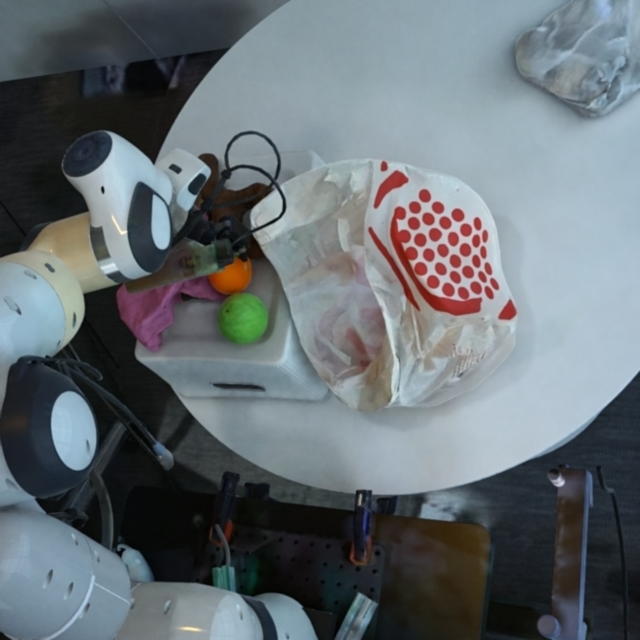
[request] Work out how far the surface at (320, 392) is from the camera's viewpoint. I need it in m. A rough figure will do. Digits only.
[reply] 1.5
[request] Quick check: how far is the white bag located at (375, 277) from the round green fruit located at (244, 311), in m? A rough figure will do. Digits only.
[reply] 0.2
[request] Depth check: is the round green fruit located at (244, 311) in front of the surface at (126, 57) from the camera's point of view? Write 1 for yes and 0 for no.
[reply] 1
